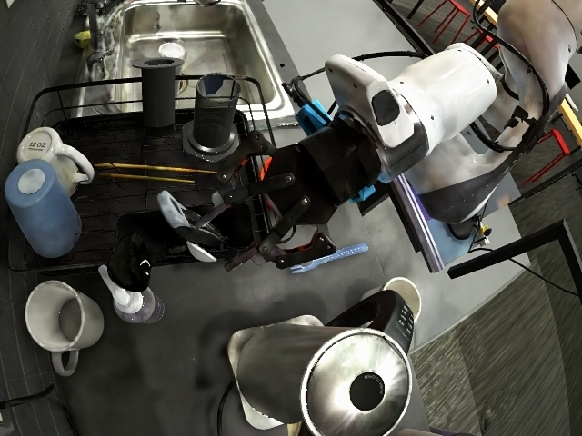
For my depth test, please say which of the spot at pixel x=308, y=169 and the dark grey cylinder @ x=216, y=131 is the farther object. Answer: The dark grey cylinder @ x=216, y=131
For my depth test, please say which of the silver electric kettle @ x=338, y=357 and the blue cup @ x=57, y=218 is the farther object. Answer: The blue cup
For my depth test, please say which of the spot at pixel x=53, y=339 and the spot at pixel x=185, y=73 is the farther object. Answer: The spot at pixel x=185, y=73
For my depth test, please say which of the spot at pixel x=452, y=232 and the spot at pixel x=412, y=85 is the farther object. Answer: The spot at pixel x=452, y=232
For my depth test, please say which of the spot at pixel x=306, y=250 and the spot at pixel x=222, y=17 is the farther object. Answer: The spot at pixel x=222, y=17
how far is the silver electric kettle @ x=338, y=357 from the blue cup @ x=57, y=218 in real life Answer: 0.351 meters
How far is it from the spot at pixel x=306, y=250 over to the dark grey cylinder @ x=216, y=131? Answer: 0.256 meters
